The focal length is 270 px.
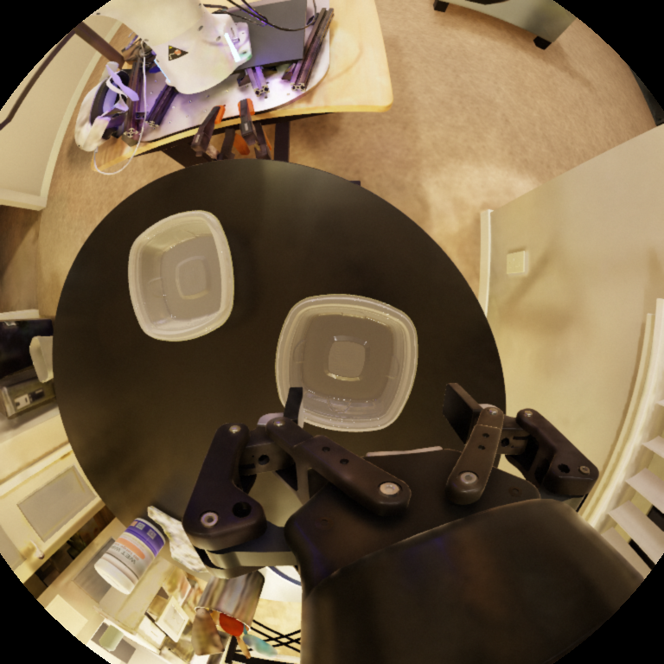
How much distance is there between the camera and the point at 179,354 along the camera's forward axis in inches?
15.98

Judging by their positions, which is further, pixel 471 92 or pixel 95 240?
pixel 471 92

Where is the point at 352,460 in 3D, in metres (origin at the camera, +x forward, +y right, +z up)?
(0.080, 0.006, -0.040)

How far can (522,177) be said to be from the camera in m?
0.973

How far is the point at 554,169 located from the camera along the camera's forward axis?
3.086ft

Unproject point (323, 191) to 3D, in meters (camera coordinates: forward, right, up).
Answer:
(0.355, -0.012, 0.199)

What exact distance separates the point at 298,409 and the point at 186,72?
1.812ft

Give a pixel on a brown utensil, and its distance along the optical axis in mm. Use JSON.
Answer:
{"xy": [204, 616], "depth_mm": 290}

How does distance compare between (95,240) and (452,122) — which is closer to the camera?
(95,240)

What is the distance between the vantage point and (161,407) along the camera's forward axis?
425 mm

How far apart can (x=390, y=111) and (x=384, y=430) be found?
133.4 centimetres

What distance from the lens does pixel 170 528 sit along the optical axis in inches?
18.12

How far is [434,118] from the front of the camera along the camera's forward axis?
3.178 feet

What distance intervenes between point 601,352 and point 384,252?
545 millimetres

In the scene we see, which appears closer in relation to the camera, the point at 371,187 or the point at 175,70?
the point at 175,70

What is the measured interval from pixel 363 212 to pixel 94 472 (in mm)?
898

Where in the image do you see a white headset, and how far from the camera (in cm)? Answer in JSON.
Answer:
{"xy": [104, 119], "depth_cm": 27.8}

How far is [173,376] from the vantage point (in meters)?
0.413

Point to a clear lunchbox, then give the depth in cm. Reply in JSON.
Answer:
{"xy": [173, 284], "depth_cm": 38.2}

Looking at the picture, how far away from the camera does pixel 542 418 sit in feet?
0.330
